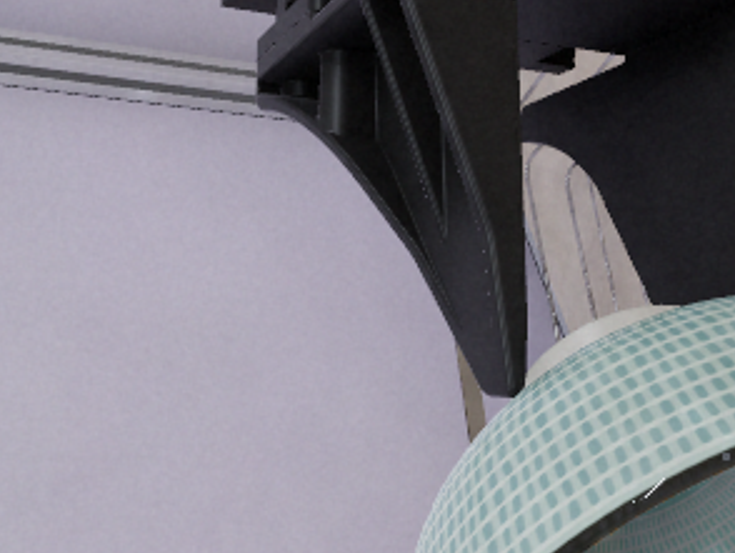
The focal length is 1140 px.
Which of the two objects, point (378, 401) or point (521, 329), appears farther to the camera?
point (378, 401)

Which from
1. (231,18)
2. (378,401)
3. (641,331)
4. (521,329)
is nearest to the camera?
(641,331)

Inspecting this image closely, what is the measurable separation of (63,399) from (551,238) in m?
0.34

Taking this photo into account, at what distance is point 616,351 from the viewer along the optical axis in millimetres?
154

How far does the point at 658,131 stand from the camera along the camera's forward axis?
24.5 centimetres

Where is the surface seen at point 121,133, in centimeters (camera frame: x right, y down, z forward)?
(-18.3, -10.6, 86.7)

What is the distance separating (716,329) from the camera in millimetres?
149

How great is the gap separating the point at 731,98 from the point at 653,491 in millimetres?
118

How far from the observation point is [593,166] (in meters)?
0.27

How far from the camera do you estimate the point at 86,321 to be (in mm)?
734

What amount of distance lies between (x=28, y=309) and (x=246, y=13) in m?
0.30

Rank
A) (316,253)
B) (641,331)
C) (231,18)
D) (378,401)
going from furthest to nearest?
(231,18) → (316,253) → (378,401) → (641,331)

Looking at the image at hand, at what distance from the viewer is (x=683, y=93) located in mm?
238

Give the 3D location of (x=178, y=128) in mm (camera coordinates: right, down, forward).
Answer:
(-144, -113, 890)

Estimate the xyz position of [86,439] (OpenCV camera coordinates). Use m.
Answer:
(-0.164, 0.095, 0.674)

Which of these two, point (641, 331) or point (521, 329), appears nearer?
point (641, 331)

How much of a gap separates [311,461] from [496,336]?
0.52 m

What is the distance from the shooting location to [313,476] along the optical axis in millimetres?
700

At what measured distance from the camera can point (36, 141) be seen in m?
0.83

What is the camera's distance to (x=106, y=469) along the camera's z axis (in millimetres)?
664

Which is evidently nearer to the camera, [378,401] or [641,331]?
[641,331]

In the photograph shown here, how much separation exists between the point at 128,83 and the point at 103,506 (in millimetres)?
366

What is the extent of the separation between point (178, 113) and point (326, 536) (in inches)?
15.04
